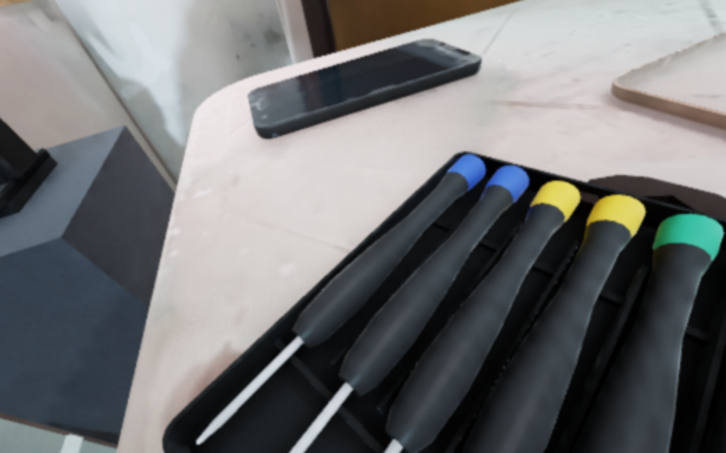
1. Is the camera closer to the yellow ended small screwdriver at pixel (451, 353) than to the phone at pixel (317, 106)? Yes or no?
yes
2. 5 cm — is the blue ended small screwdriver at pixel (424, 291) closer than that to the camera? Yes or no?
no
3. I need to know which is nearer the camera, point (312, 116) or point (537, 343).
point (537, 343)
